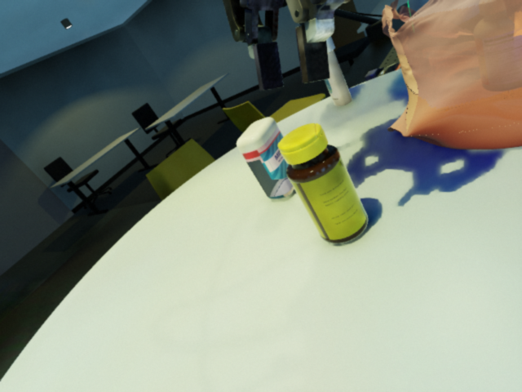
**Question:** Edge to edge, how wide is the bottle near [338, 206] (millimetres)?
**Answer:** 47

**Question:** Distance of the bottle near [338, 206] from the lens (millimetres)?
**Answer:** 275

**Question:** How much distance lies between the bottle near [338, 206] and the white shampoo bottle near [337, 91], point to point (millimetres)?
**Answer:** 352

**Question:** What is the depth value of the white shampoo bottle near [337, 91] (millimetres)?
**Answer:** 563

